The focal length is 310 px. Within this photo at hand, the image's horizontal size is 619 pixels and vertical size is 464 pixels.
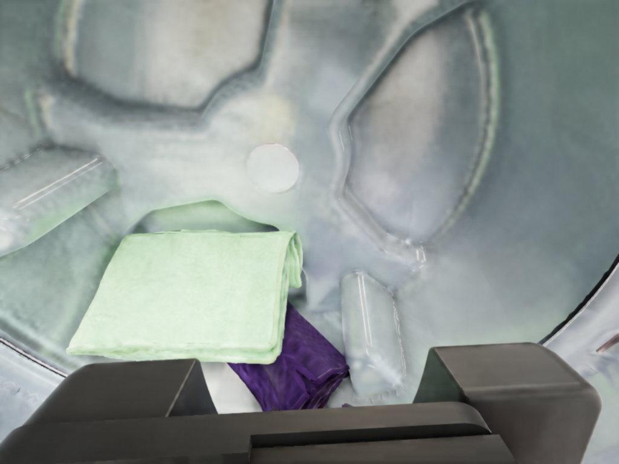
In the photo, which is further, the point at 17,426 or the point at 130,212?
the point at 130,212

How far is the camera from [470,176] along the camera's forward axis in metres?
0.169

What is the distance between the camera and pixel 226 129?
0.147 metres

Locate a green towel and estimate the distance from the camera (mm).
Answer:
(169, 274), 166 mm

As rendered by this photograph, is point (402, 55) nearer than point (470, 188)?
Yes

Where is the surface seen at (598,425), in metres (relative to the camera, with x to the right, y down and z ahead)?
(0.092, 0.062, 0.100)

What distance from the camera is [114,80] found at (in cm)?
15.3

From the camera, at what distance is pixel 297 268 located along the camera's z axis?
0.171 m

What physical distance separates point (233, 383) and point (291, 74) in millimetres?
165

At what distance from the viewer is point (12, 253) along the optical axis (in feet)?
0.459

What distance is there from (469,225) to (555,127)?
0.069m

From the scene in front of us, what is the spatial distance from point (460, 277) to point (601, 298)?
7.0cm

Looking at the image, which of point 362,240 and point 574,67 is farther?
point 362,240

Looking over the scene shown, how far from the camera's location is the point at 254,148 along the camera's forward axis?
0.151 metres

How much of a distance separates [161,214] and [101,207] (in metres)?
0.031

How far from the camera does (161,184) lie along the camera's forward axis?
0.544 ft

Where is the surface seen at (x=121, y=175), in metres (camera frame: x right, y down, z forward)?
(-0.099, -0.030, 0.164)

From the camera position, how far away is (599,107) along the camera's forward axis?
88 mm
